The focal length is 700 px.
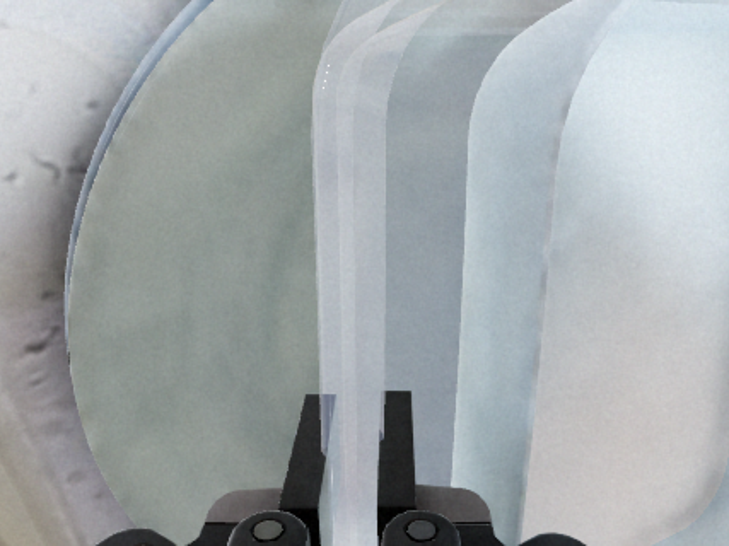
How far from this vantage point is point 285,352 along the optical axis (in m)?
0.227

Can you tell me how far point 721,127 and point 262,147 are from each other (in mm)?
132

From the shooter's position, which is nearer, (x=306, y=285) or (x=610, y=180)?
(x=610, y=180)

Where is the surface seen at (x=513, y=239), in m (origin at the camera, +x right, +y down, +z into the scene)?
(0.028, -0.006, 0.129)

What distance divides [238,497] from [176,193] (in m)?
0.091

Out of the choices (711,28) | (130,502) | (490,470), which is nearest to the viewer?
(490,470)

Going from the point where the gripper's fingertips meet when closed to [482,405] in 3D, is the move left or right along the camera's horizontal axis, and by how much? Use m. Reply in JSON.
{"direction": "right", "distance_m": 0.027}

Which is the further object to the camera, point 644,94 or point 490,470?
point 644,94

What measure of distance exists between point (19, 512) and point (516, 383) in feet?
0.606

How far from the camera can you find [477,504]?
0.117 m

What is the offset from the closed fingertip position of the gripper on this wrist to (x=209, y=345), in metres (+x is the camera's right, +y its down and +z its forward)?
(-0.044, -0.015, 0.054)

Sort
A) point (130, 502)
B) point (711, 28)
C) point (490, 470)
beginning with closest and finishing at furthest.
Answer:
point (490, 470) → point (711, 28) → point (130, 502)

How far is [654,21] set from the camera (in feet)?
0.523

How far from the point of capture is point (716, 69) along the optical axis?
18.8 cm

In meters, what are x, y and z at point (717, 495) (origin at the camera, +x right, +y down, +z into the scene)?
(0.128, 0.081, 0.247)

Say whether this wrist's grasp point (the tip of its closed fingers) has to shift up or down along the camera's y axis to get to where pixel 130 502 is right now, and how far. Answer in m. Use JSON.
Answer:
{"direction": "down", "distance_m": 0.031}

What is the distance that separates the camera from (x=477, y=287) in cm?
14.9

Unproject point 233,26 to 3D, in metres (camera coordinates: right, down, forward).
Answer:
(-0.033, -0.062, 0.176)

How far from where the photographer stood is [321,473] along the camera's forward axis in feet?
0.400

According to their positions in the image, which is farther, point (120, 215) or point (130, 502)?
point (130, 502)

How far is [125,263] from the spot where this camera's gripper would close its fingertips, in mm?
78

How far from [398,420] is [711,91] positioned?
0.431 feet

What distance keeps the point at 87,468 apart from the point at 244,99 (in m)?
0.128

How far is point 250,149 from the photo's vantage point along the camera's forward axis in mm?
192

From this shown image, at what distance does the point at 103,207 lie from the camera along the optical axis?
17.5 cm

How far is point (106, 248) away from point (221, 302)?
3.8 cm

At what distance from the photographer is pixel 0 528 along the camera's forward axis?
0.263 metres
